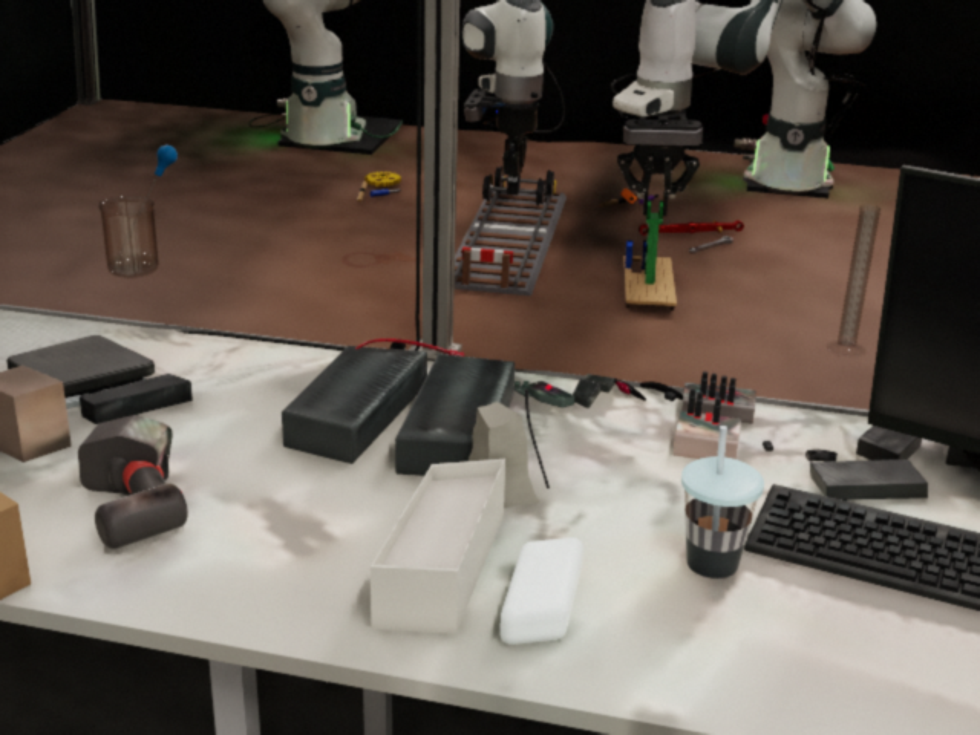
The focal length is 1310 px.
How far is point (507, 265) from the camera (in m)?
2.230
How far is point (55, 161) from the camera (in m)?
2.824
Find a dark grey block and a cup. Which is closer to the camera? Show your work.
Dark grey block: at (861, 487), depth: about 168.9 cm
Cup: at (714, 525), depth: about 148.7 cm
Compare the depths: 148.7 < 168.9
Closer to the camera: cup
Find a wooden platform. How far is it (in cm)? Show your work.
Location: (656, 284)
Opposite edges: (647, 214), (650, 304)
Span in pixels = sqrt((650 - 647)^2 + (304 - 214)^2) = 90 px
True span: about 15.5 cm
Distance from the camera = focal length * true span / span in pixels = 1310 * 15.5 / 90 = 225.6 cm
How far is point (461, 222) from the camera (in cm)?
255.0
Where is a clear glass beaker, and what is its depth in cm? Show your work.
Location: (137, 245)
Opposite edges: (125, 196), (132, 278)
Span in pixels = sqrt((132 - 125)^2 + (278 - 196)^2) = 82 px
True span: about 14.9 cm
Distance from the camera = focal length * true span / span in pixels = 1310 * 14.9 / 82 = 238.0 cm
